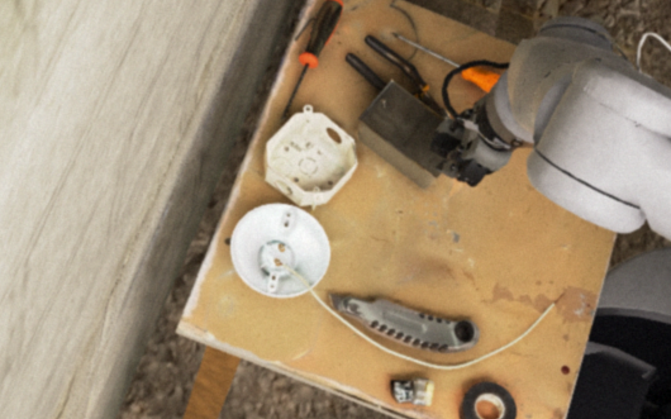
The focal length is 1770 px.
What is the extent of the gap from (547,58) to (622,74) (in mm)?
197

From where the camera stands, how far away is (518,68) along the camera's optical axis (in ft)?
5.127

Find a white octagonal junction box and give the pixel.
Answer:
(295, 157)

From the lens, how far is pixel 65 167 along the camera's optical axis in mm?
1074

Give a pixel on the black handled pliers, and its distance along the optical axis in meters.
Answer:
[385,52], 2.015 meters

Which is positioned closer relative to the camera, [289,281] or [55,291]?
[55,291]

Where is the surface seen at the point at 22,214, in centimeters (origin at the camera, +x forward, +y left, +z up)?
(98.3, 17.4, -0.3)

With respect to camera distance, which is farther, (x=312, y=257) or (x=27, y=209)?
(x=312, y=257)

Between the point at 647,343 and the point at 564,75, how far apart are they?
3.479 ft

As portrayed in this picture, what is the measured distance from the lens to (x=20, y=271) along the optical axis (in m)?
1.063

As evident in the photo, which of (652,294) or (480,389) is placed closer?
(480,389)

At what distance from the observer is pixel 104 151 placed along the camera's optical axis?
122.7cm

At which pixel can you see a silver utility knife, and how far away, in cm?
(389, 313), 187.7 cm

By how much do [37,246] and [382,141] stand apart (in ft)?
2.909

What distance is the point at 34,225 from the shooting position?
1.046 meters

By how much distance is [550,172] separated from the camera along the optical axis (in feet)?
4.359

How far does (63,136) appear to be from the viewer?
1020 mm

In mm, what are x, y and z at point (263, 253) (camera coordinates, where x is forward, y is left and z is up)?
(1877, 76, -47)

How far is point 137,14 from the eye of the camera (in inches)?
44.08

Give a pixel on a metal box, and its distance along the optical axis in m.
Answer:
[394,161], 1.955 m

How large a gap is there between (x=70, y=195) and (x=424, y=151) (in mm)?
833
